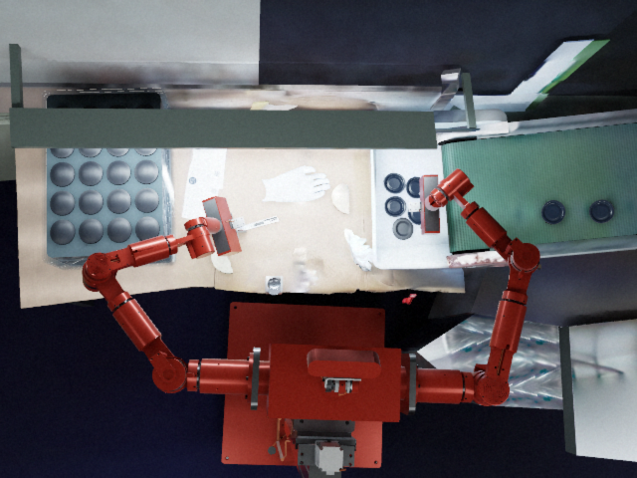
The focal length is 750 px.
Seen from the camera, the dark round disc located at (397, 183) lies at a depth of 2.32 metres.
The white cotton glove located at (293, 188) and the point at (584, 113) differ in depth, and the closer of them is the white cotton glove located at (293, 188).
From the lens, the white cloth located at (362, 260) is about 2.25 metres away.
Judging by eye, the shallow round container located at (401, 224) is 2.30 metres from the camera.
The point at (515, 447) sits 2.98 metres from the camera.
The point at (161, 154) lies at roughly 2.04 metres from the camera.
From the viewpoint of this photo, the point at (508, 1) is 1.62 metres away.
The camera sees the point at (593, 202) at a depth of 2.09 metres.
